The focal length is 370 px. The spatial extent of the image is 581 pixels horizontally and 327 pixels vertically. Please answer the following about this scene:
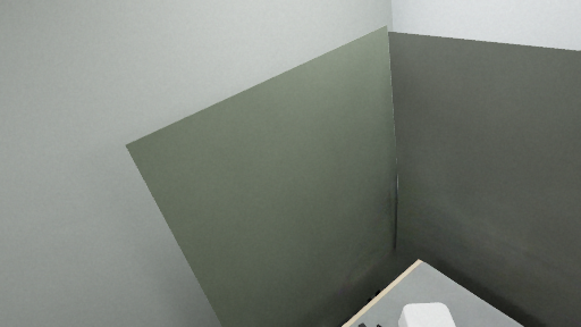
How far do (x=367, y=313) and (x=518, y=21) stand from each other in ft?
4.935

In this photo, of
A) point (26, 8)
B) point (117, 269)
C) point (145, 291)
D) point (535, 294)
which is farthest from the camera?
point (145, 291)

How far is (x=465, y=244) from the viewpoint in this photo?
5.810 feet

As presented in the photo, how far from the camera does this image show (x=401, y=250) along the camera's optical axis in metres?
2.264

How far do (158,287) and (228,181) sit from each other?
102.0 centimetres

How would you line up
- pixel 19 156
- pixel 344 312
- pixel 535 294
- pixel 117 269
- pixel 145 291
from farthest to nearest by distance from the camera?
pixel 344 312 → pixel 145 291 → pixel 117 269 → pixel 535 294 → pixel 19 156

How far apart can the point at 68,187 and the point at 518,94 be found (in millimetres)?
1793

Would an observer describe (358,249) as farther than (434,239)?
Yes

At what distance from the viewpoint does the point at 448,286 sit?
66.32 inches

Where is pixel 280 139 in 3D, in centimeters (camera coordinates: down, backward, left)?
(-9.9, -149.7, 3.9)

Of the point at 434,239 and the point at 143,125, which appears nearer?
the point at 143,125

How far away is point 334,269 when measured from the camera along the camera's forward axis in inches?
79.67

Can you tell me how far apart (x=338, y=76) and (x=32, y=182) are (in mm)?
1344

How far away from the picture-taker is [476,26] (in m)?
1.880

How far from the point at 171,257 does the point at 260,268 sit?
0.622 m

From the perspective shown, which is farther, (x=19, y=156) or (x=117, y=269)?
(x=117, y=269)

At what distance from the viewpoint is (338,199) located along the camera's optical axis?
183.8cm

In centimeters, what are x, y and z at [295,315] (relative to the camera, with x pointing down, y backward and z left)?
(80.4, -196.4, -2.7)

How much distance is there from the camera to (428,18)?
6.853 ft

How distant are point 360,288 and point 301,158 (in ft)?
3.569

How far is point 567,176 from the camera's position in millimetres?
1217

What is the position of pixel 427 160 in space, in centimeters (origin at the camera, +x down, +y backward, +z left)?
(-1.3, -171.2, -63.2)

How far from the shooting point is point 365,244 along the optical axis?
2.119 m
